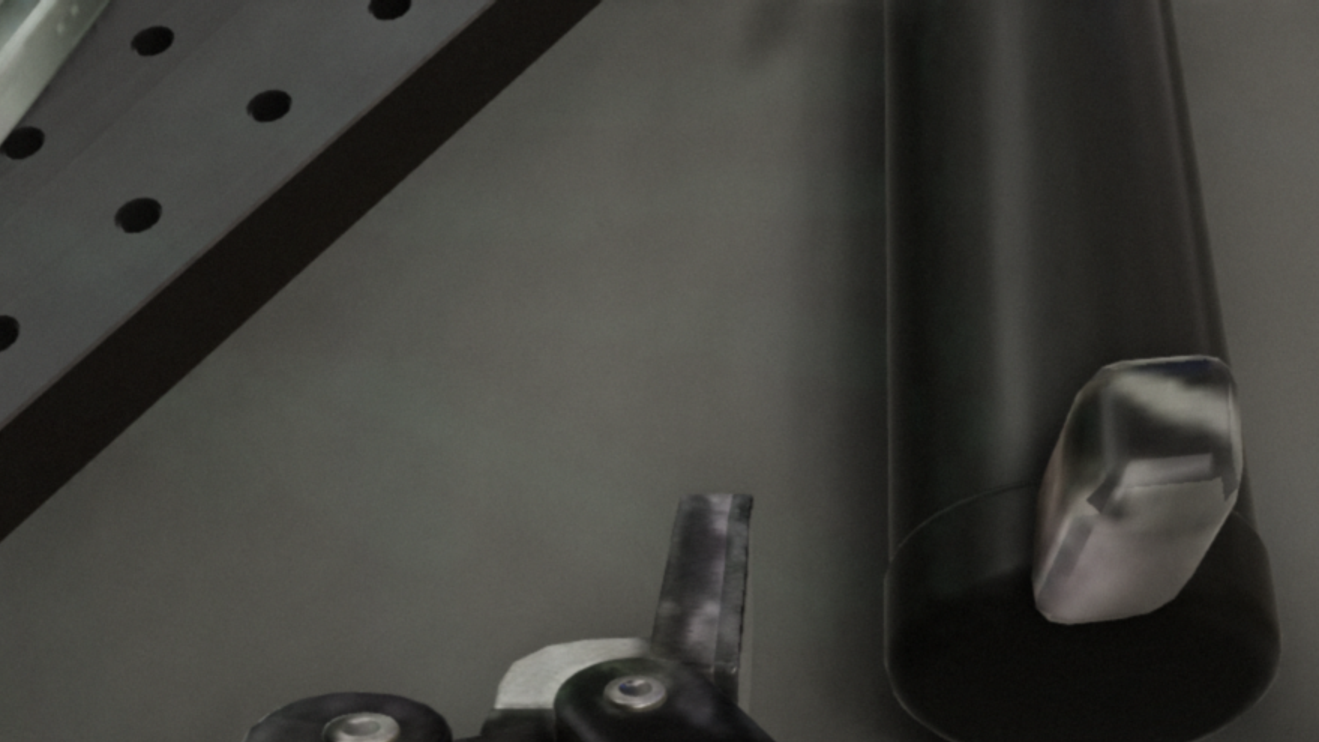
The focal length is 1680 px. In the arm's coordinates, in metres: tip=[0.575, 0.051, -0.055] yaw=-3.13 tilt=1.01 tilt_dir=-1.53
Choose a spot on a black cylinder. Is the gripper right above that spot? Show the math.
Black cylinder: at (1064, 188)
Spot straight below the gripper: (1064, 708)
Offset right in the picture ≈ 0.000 m
Offset up in the picture ≈ 0.044 m
Picture right, in the arm's axes = (cos(yaw), sin(yaw)) = (cos(-3.13), sin(-3.13)) = (-1.000, -0.012)
Picture up, in the arm's axes = (-sin(yaw), cos(yaw)) = (0.012, -1.000)
Move = offset right × picture right + offset up × picture up = 0.000 × (-1.000, -0.012) + 0.044 × (0.012, -1.000) = (0.001, -0.044) m
New position = tip + move = (0.575, 0.051) + (0.001, -0.044) = (0.576, 0.007) m
Distance to move = √(0.001² + (-0.044)²) = 0.044 m
Lined up (within 0.02 m)? 0.044 ≥ 0.02, so no
